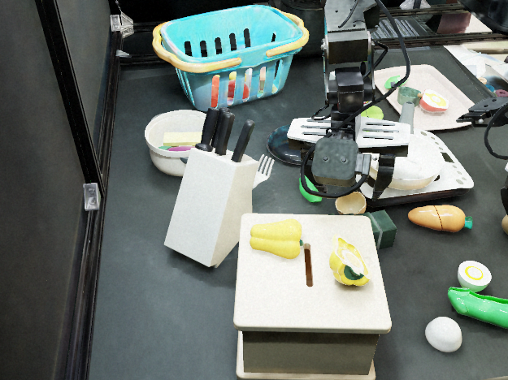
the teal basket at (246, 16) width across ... 24.7 cm
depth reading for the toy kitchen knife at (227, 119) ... 63.8 cm
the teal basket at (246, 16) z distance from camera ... 102.7 cm
